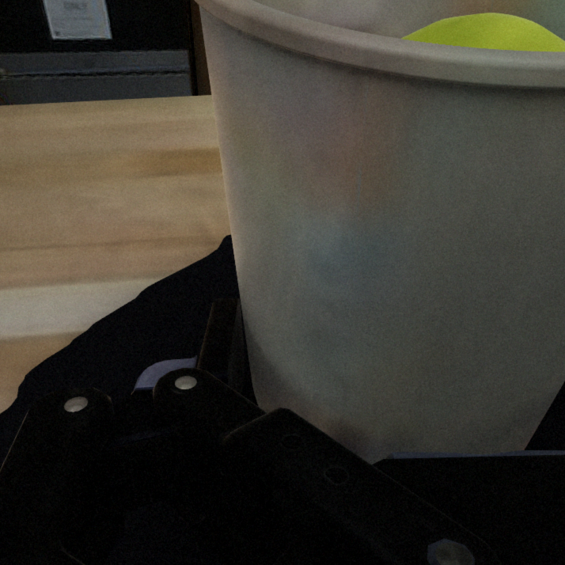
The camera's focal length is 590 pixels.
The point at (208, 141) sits 324 mm from the camera.
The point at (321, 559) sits 75 mm from the camera.
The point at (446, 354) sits 104 mm from the camera.
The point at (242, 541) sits 94 mm from the camera.
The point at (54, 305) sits 226 mm from the camera.
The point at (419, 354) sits 105 mm from the camera.
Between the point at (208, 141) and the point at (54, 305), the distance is 139 mm.
